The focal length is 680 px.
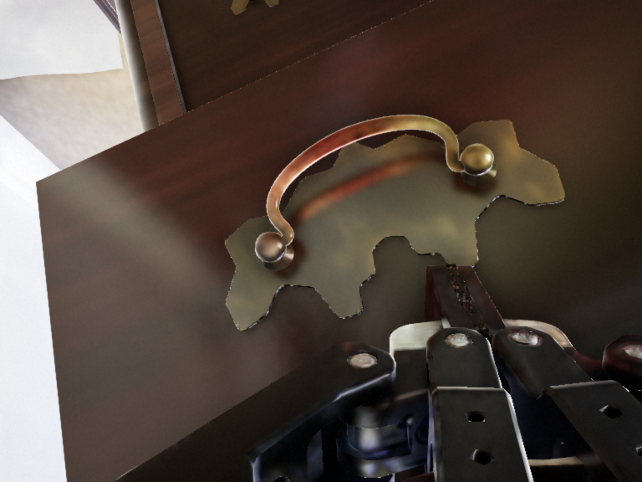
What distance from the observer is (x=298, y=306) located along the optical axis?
7.54 inches

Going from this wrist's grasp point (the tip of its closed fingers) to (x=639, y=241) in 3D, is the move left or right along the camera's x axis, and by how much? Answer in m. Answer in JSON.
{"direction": "right", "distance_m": 0.048}

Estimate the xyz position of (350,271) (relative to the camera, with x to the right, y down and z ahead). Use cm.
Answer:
(0.8, 0.8, 19.0)

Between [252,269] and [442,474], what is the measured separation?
0.121m

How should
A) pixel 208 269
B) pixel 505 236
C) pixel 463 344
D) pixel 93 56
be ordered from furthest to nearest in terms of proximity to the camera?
1. pixel 93 56
2. pixel 208 269
3. pixel 505 236
4. pixel 463 344

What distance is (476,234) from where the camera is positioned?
0.185 metres

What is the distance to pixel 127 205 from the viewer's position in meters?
0.225

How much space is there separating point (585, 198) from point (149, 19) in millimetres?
460

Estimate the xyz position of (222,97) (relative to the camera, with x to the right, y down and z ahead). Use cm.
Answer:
(-3.4, -4.9, 23.3)

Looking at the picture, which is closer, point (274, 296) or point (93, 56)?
point (274, 296)

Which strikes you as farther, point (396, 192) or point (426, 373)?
point (396, 192)

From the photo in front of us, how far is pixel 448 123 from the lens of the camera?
203 millimetres

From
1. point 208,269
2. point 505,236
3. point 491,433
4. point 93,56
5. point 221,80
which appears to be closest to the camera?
point 491,433

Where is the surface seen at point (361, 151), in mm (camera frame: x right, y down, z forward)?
(12, -27, 206)

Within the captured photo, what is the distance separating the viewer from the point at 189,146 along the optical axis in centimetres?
22.8

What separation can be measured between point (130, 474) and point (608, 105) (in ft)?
0.525

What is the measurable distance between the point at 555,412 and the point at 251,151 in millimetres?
143

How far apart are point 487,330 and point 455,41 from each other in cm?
11.5

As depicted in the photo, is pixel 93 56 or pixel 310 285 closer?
pixel 310 285

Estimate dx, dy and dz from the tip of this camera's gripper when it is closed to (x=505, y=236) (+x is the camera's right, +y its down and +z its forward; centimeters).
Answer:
(1.8, -1.7, 1.1)

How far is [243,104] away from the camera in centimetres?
22.9

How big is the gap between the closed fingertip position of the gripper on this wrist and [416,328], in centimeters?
3.2

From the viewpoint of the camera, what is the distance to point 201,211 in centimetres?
21.5

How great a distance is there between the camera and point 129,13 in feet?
1.854

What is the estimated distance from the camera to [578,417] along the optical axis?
9.5cm

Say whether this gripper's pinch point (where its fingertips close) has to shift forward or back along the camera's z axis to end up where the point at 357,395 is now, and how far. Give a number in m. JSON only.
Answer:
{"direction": "back", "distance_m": 0.058}
